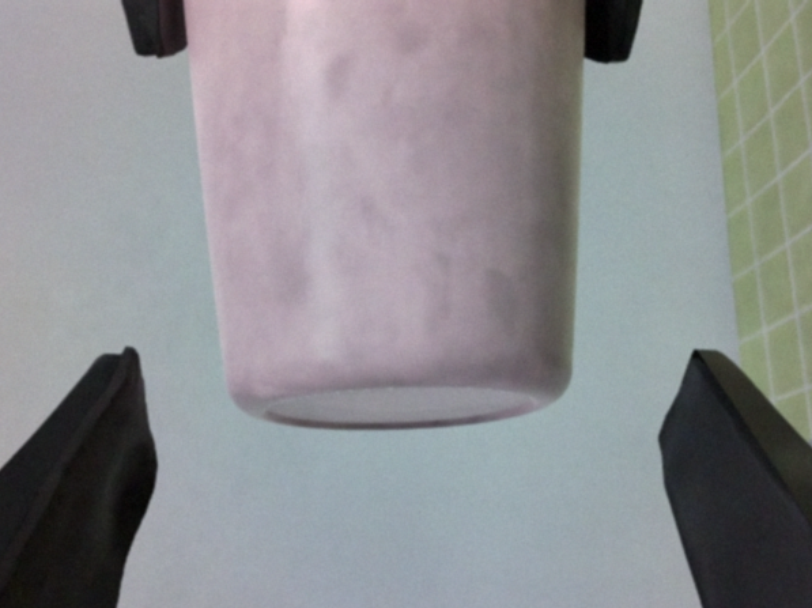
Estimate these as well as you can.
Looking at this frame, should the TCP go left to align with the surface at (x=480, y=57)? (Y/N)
N.
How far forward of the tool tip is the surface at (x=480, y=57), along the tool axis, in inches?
0.9
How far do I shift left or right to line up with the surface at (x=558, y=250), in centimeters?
2.4 right
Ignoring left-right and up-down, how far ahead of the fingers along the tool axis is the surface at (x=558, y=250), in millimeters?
9
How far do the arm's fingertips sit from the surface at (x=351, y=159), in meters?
0.042
